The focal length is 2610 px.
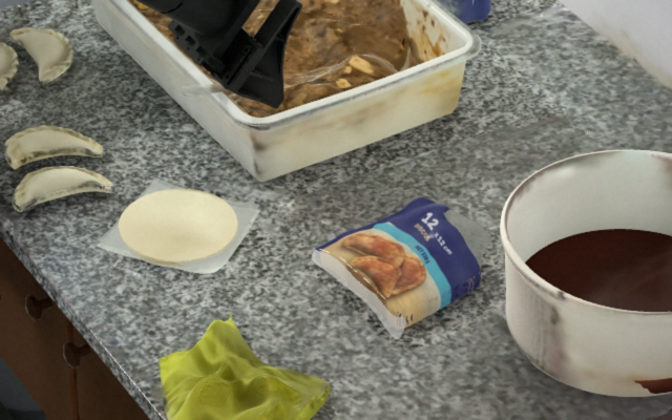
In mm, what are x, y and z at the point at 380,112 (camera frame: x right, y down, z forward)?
(46, -100, 2702)

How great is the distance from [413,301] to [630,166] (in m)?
0.256

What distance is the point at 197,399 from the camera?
7.719 ft

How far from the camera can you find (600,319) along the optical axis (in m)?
2.352

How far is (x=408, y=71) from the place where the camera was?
8.782ft

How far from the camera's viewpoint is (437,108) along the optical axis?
108.38 inches

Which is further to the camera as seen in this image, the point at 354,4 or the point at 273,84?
the point at 354,4

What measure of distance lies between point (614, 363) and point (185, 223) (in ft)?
1.573

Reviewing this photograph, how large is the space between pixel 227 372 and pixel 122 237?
0.830 ft

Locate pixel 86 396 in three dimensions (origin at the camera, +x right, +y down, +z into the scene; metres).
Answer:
(-0.263, 0.196, 2.750)

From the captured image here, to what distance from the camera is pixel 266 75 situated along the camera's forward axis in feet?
7.710

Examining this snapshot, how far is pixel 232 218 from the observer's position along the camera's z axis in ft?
8.570

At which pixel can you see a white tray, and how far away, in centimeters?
[302,134], 265.7 centimeters

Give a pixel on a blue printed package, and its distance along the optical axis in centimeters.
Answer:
(403, 251), 254.4 centimeters

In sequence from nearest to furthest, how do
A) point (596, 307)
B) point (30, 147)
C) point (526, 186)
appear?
point (596, 307) → point (526, 186) → point (30, 147)

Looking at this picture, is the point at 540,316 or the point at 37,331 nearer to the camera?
the point at 540,316

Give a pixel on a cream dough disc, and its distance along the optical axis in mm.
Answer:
(187, 221), 2609 mm

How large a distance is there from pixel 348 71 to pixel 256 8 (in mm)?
189

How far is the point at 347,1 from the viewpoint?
285.3 cm

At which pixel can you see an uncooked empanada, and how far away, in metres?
(29,145), 2.689 metres

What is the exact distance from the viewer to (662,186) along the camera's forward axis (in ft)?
8.357
